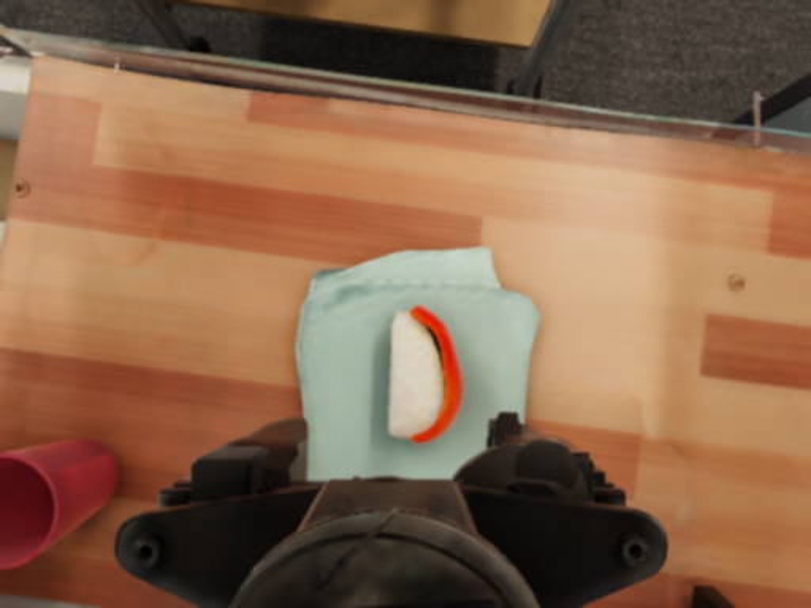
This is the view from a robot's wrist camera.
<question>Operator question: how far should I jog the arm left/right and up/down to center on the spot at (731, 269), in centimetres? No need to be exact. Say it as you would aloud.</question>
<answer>right fifteen centimetres and up seven centimetres</answer>
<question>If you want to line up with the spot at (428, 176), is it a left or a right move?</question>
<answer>right</answer>
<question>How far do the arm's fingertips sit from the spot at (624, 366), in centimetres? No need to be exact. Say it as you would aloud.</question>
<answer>fifteen centimetres</answer>
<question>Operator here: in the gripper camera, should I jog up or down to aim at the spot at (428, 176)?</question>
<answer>up</answer>
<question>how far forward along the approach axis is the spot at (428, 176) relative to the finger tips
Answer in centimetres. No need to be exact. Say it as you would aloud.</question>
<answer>ten centimetres</answer>
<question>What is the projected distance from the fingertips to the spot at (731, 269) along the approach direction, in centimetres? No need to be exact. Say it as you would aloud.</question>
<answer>ten centimetres</answer>
